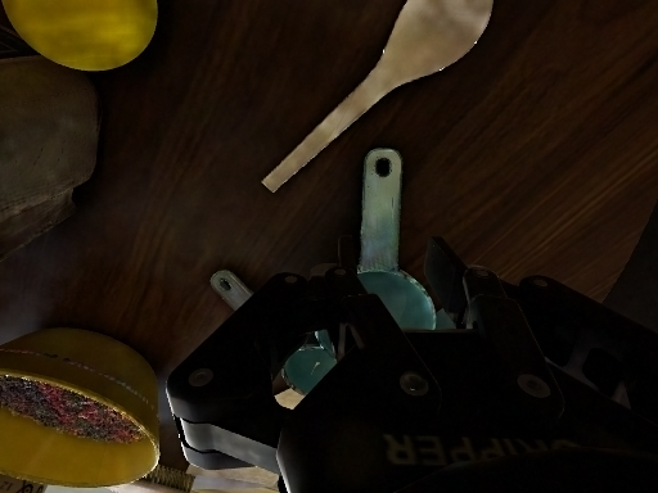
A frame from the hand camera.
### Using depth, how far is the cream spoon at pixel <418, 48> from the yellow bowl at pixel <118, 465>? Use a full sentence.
The real-world distance between the cream spoon at pixel <418, 48> and the yellow bowl at pixel <118, 465> is approximately 41.5 cm.

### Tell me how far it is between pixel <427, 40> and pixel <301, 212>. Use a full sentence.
The real-world distance between pixel <427, 40> and pixel <301, 212> is approximately 11.8 cm.

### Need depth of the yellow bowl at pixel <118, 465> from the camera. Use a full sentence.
The yellow bowl at pixel <118, 465> sits 30.4 cm from the camera.

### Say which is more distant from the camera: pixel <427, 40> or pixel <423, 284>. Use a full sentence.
Of pixel <427, 40> and pixel <423, 284>, the more distant from the viewpoint is pixel <423, 284>.

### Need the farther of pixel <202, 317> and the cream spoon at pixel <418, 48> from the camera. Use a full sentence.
As for pixel <202, 317> and the cream spoon at pixel <418, 48>, the farther away is pixel <202, 317>.

